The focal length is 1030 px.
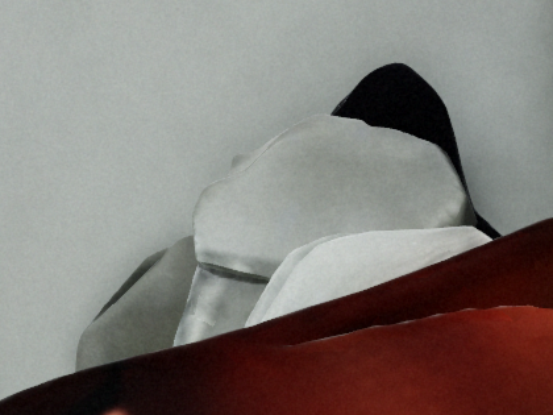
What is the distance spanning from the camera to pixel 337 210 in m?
0.32

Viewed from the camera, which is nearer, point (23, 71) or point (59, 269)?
point (59, 269)

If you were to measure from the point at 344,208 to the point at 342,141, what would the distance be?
0.03 m

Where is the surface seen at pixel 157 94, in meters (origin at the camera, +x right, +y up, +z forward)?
(-0.051, 0.048, 0.442)

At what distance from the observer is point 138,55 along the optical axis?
45.2 centimetres

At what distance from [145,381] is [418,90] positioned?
8.69 inches

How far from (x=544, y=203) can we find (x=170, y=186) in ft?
0.50

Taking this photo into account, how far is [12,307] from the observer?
17.19 inches

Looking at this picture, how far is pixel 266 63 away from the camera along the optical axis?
428 mm

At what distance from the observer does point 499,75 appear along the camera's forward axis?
15.35 inches

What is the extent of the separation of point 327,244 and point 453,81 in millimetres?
183

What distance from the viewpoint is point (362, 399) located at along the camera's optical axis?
0.16 meters

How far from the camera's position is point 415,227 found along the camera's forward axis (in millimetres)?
318

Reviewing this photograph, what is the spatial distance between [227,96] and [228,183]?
0.327ft

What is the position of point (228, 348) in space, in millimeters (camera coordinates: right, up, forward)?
(-8, -23, 167)

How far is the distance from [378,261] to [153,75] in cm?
25.0

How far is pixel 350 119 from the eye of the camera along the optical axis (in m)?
0.36

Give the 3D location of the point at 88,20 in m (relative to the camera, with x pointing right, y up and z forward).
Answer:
(-0.084, 0.083, 0.467)

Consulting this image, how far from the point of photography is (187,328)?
295mm
